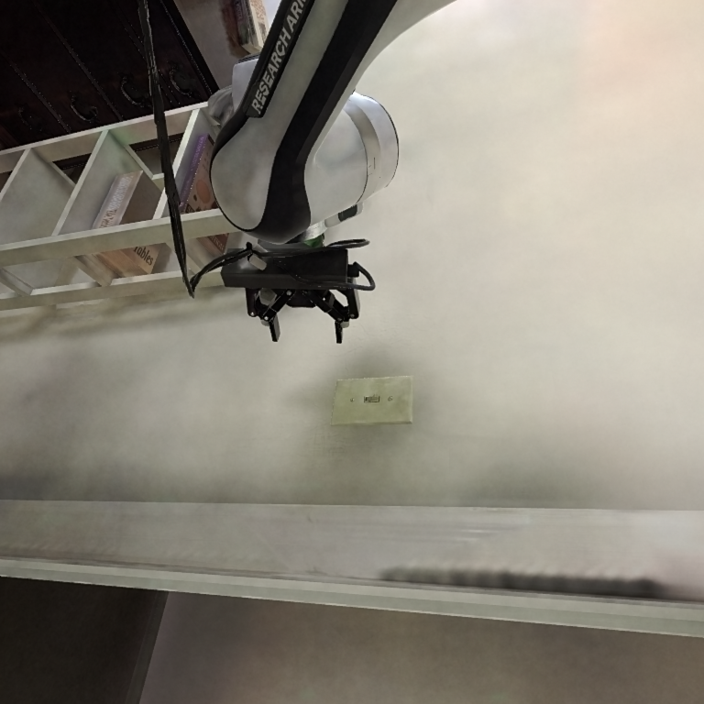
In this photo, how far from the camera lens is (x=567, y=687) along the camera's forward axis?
4.344 ft

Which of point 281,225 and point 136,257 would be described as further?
point 136,257

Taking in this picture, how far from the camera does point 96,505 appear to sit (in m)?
0.71

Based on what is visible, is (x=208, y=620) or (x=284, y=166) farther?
(x=208, y=620)

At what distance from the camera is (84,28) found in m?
1.04

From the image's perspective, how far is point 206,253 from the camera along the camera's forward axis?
922mm

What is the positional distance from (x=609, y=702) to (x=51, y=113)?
2.25 m

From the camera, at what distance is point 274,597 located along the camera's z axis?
0.63 metres

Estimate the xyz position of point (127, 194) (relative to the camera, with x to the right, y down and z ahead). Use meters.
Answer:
(-0.472, -0.331, 0.951)

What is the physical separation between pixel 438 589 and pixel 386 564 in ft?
0.21

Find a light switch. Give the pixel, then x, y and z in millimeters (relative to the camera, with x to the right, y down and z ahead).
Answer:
(396,411), at (65, 87, 663)

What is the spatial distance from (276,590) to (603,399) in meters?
0.52

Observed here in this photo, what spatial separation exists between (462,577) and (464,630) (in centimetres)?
119.2

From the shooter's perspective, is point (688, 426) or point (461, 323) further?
point (461, 323)

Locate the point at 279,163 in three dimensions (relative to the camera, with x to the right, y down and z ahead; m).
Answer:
(-0.052, -0.134, 0.321)

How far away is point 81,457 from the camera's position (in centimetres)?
79.9

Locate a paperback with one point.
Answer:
[238,5]

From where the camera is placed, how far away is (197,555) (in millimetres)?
619

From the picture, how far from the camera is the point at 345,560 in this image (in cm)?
55.6
